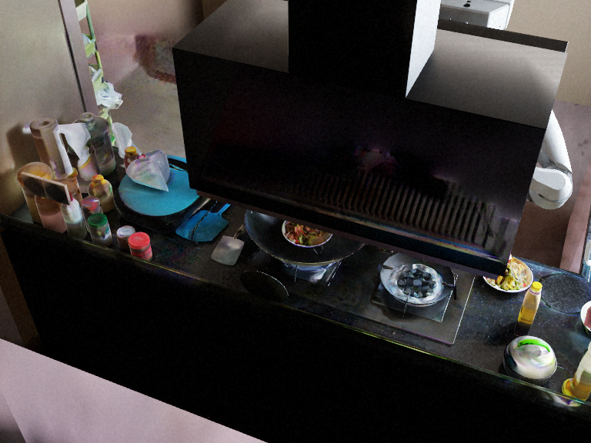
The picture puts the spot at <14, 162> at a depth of 2.6 m.
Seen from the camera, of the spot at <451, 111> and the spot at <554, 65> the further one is the spot at <451, 111>.
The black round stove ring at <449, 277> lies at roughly 2.3 m from the camera.
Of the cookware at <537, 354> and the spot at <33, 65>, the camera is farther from the spot at <33, 65>.
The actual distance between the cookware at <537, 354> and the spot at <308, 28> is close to 1.2 m.
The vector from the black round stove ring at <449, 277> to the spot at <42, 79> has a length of 1.7 m.
